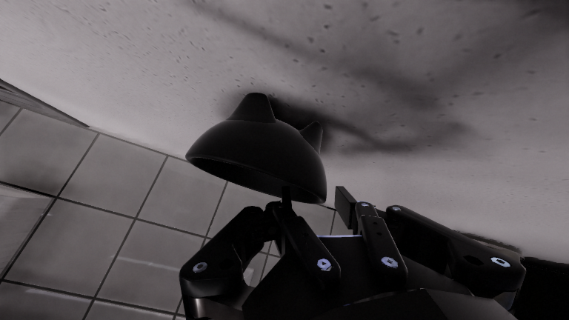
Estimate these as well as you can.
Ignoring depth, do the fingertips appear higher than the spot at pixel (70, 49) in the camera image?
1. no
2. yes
1. no
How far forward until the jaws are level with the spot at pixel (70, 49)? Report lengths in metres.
0.021 m
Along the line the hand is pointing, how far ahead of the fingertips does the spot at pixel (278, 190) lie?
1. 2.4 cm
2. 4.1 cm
2. 4.1 cm
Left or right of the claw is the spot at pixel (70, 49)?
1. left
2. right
1. left
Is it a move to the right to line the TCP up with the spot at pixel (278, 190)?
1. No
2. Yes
1. No
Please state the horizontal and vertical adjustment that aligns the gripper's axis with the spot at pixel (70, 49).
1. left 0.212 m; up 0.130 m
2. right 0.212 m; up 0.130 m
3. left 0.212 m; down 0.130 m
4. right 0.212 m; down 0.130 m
1. left 0.212 m; up 0.130 m
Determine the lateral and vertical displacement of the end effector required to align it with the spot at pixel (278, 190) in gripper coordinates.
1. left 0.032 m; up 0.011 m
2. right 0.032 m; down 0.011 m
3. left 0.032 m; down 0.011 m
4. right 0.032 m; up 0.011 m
3. left 0.032 m; down 0.011 m
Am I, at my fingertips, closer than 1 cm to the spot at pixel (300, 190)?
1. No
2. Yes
1. No
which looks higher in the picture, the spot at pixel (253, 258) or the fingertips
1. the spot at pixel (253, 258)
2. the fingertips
2. the fingertips
